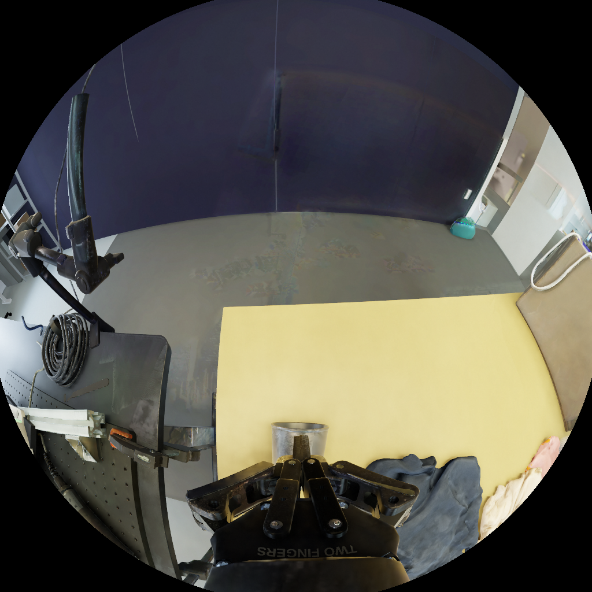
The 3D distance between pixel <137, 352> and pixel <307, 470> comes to 313 millimetres.
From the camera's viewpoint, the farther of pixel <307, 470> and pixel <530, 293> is pixel <530, 293>.
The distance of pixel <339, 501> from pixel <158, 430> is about 265 millimetres.
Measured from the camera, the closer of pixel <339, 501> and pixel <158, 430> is pixel <339, 501>.
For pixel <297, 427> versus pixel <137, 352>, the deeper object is pixel <137, 352>.
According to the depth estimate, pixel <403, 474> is 174 millimetres from the camera.
